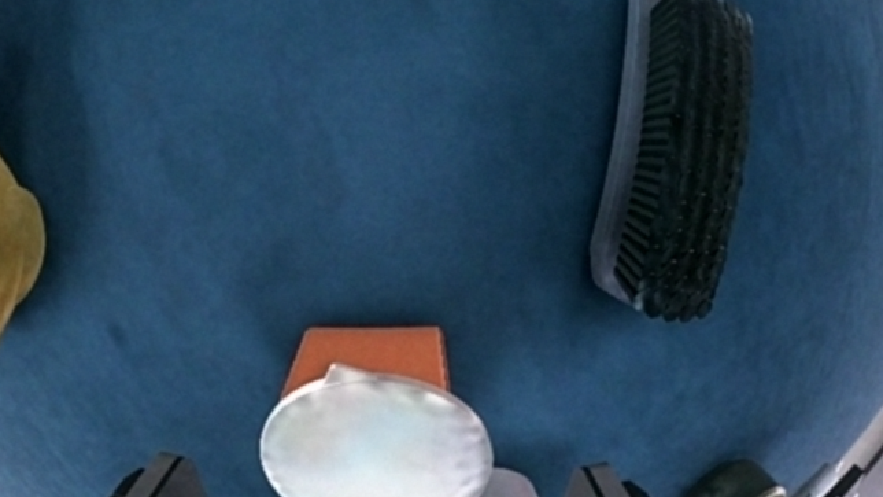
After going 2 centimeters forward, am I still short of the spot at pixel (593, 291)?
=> yep
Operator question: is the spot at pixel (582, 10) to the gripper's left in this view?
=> nope
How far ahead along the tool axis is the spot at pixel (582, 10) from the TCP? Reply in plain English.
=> The spot at pixel (582, 10): 4.6 centimeters.
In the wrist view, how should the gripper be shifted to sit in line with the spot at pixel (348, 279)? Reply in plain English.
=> 1.1 centimeters left and 3.7 centimeters up in the gripper's frame.
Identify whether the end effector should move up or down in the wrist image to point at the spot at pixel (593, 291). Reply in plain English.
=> Up, in its own frame.
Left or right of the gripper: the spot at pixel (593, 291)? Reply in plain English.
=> Easy: right.
